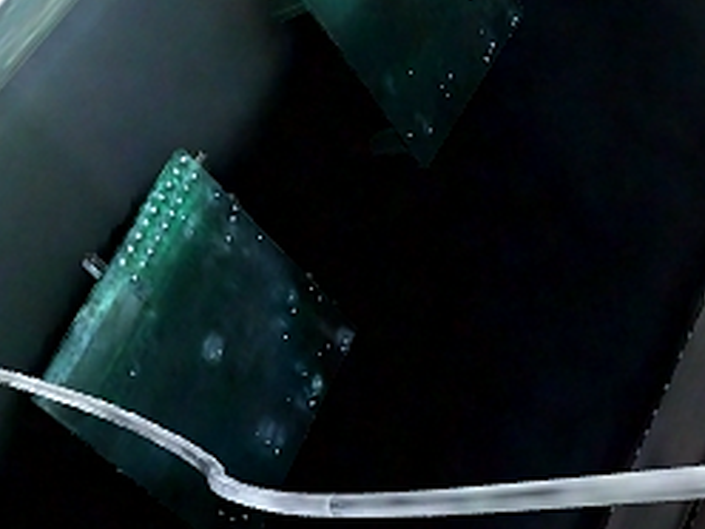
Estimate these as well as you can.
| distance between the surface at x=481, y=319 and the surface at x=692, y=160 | 18.2 centimetres |
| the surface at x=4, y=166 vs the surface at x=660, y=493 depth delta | 25.9 centimetres |
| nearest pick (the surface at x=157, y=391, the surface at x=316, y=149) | the surface at x=157, y=391 |
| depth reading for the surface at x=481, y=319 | 48.6 centimetres |
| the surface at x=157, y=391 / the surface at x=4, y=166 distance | 7.9 centimetres |
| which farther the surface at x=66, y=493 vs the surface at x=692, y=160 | the surface at x=692, y=160 |
